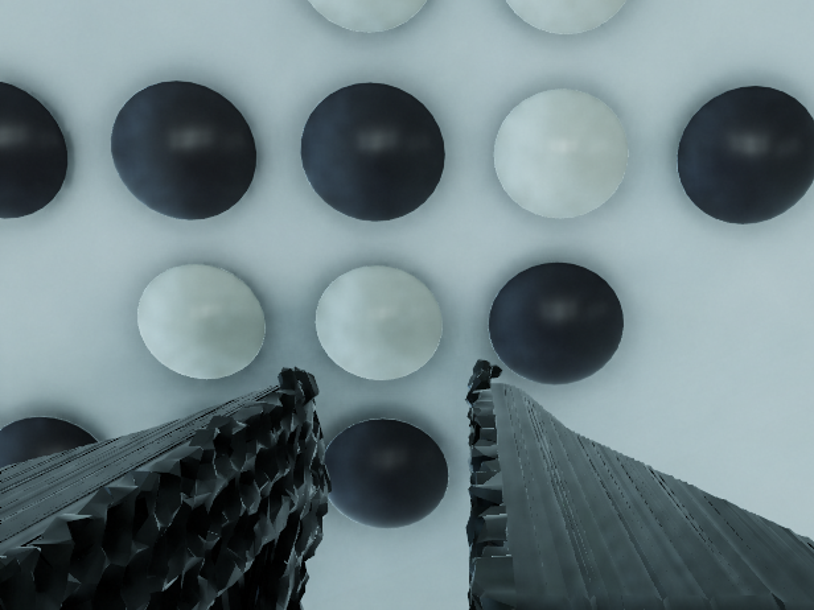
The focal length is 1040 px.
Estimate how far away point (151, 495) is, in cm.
6.8
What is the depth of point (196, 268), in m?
0.137
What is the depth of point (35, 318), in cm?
14.2
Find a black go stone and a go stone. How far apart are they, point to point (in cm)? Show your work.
Black go stone: pixel (368, 474), depth ≈ 14.4 cm
Go stone: pixel (369, 321), depth ≈ 13.6 cm
Difference across the image ≈ 2.2 cm
Depth difference = 14.4 − 13.6 = 0.8 cm
Straight-line distance = √(difference across the image² + depth difference²) = √(2.2² + 0.8²) = 2.3 cm
